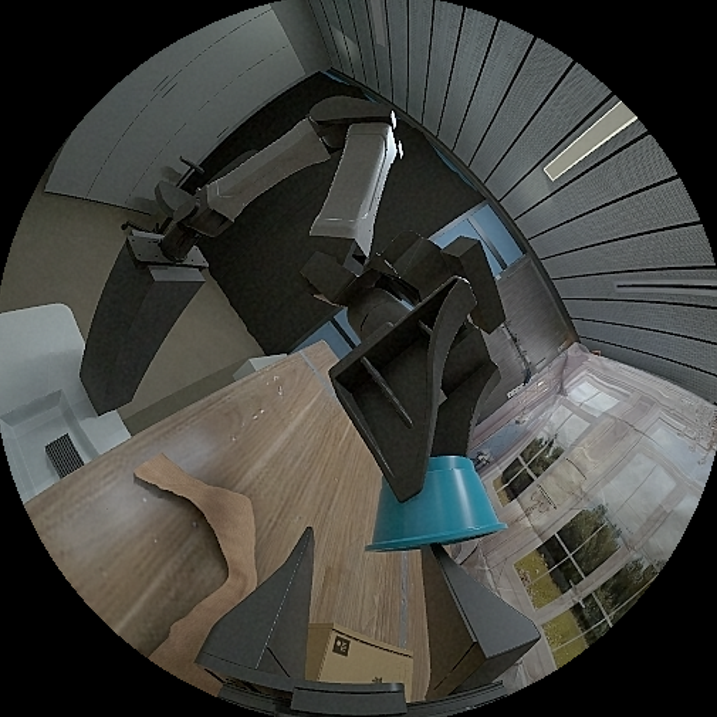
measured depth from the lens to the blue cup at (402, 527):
3.6 inches
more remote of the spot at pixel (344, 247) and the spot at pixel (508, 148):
The spot at pixel (508, 148)
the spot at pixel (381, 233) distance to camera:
69.6 inches
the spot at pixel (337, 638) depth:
4.9 inches
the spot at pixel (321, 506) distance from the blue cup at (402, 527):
11.7 inches
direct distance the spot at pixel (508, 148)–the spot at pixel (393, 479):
76.0 inches
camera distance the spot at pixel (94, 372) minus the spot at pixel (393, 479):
10.8 inches
